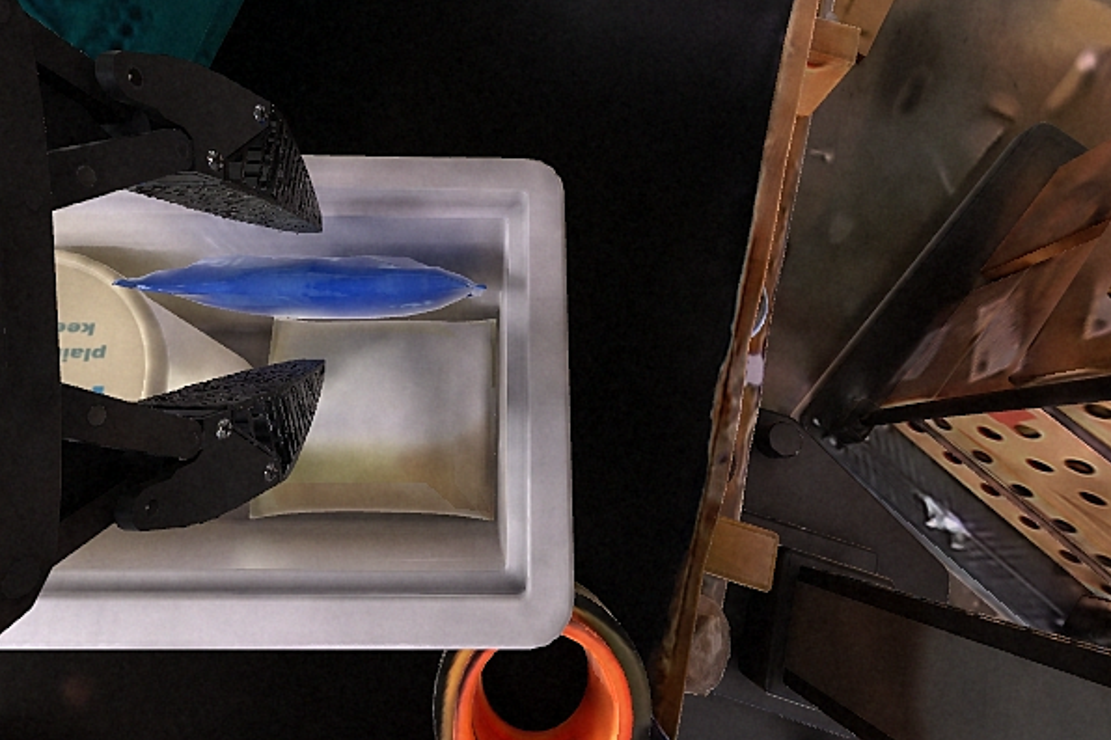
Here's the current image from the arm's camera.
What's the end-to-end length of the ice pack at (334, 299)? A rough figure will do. 0.11 m
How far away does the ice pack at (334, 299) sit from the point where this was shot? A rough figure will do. 0.18 m
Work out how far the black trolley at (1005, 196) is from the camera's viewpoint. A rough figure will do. 1.13 m
